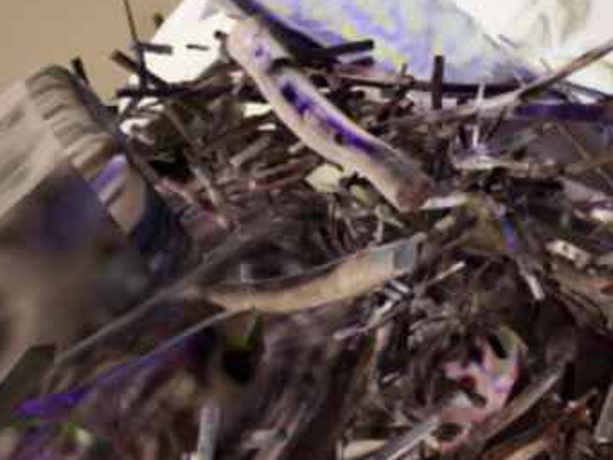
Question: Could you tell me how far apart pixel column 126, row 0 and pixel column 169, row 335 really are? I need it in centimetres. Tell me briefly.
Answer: Looks like 122.5 cm.

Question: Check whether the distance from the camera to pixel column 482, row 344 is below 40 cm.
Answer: No

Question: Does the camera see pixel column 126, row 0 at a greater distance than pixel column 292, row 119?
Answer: Yes

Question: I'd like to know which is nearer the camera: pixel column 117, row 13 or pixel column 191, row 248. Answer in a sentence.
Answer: I'd say pixel column 191, row 248.

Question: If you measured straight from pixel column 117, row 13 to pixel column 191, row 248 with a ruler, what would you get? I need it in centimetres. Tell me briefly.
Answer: Estimated: 119.7 cm.

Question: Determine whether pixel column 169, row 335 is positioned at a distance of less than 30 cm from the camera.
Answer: No

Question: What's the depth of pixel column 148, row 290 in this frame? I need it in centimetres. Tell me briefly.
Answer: Approximately 69.4 cm.

